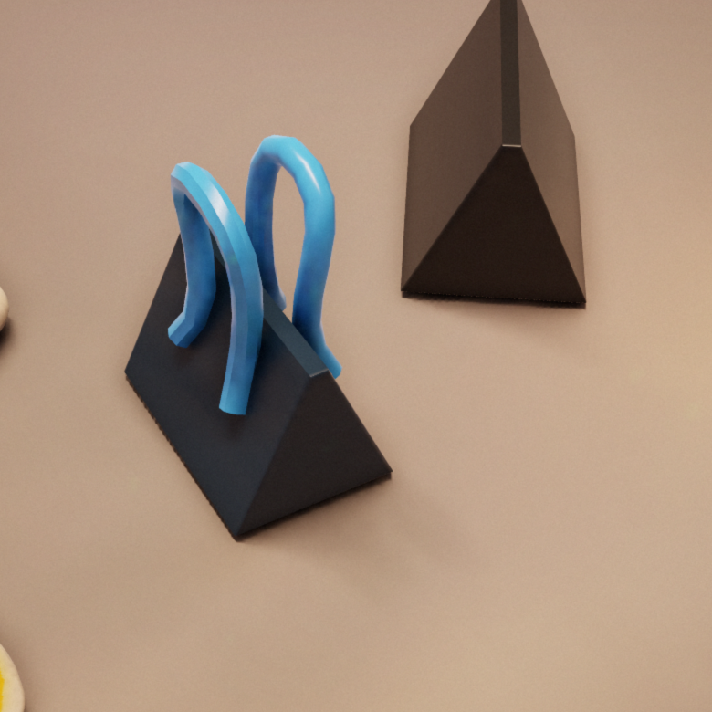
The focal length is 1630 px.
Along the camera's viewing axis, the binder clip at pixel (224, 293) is 24.0 cm out.
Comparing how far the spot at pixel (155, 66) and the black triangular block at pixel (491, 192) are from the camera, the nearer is the black triangular block at pixel (491, 192).
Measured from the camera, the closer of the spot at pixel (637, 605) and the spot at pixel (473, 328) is the spot at pixel (637, 605).
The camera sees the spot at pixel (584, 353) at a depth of 27.1 cm.
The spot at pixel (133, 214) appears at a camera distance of 29.3 cm.
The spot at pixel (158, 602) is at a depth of 23.0 cm.
